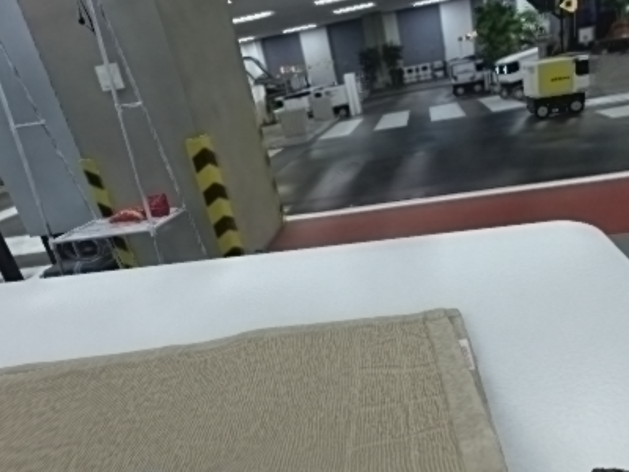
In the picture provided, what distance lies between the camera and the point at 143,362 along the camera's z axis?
33.8 centimetres

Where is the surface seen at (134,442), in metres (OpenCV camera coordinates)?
(-0.103, 0.123, 0.276)

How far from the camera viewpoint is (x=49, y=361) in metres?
0.41

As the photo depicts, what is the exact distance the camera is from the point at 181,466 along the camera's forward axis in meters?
0.25

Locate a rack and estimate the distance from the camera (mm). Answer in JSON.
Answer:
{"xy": [150, 227], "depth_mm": 1983}

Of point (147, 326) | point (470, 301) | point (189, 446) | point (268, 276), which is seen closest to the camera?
point (189, 446)

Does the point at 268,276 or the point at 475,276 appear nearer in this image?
the point at 475,276

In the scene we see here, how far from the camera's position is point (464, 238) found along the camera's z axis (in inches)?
16.78

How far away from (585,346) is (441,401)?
0.362 feet

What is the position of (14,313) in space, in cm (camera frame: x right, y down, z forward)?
(-32.8, 8.6, 53.0)

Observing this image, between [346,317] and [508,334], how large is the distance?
5.11 inches

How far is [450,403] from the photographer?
0.719ft

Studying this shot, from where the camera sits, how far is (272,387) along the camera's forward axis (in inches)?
11.05

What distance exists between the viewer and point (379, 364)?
0.887ft

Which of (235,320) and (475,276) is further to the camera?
(235,320)

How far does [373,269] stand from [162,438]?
8.76 inches

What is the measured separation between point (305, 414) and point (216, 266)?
0.983ft

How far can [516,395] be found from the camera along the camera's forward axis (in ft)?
0.77
